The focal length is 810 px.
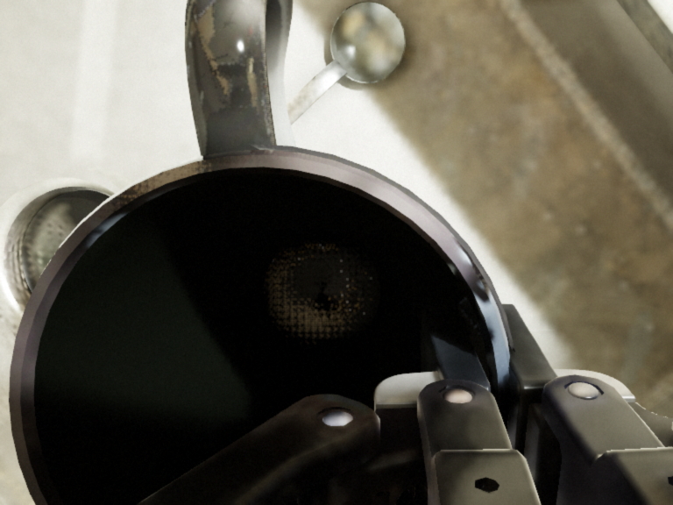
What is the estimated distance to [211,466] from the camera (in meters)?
0.105

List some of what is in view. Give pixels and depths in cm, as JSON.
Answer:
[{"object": "spoon", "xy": [372, 28], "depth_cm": 42.5}]

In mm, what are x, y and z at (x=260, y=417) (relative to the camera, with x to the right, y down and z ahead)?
(-22, 48, 237)

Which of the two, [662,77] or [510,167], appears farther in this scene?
[510,167]

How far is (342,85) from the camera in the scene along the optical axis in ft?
1.421

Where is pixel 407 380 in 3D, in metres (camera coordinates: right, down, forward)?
(0.012, 0.022, 0.139)

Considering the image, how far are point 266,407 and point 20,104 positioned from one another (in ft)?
0.927

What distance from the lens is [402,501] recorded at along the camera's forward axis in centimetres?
12.2

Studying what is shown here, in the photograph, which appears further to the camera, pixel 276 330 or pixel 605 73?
pixel 605 73

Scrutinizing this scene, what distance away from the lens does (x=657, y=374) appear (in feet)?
1.446

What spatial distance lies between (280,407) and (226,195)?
0.318 feet

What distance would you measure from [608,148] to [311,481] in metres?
0.363

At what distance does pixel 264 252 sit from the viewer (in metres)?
0.274

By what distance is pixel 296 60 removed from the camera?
0.433 meters

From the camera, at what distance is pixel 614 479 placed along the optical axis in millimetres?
97

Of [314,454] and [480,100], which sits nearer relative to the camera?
[314,454]

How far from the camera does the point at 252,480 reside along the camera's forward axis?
0.101 meters

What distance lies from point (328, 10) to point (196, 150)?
0.103 metres
